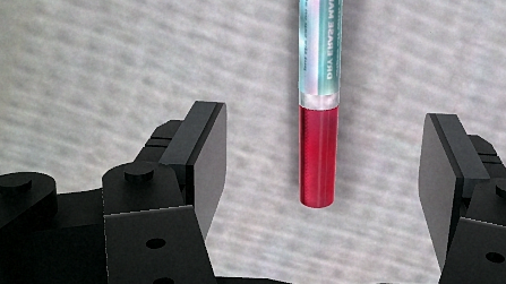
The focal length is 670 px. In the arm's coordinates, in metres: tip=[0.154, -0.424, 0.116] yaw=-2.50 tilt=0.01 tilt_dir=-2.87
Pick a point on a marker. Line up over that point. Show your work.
Marker: pixel (315, 65)
Where the gripper would land: (324, 44)
Gap right in the picture ≈ -0.003 m
Gap up in the picture ≈ -0.008 m
Picture right, in the arm's axes = (cos(yaw), sin(yaw)) = (cos(-2.50), sin(-2.50)) = (-0.801, -0.598)
Picture up, in the arm's axes = (-sin(yaw), cos(yaw)) = (0.598, -0.801)
Move = gap right * picture right + gap up * picture up = -0.003 * (-0.801, -0.598) + (-0.008) * (0.598, -0.801) = (-0.002, 0.008) m
Goal = tip + move = (0.154, -0.424) + (-0.002, 0.008) = (0.152, -0.416) m
Length of the move = sqrt((-0.002)^2 + 0.008^2) = 0.008 m
Lined up already (within 0.02 m)? 0.008 < 0.02, so yes
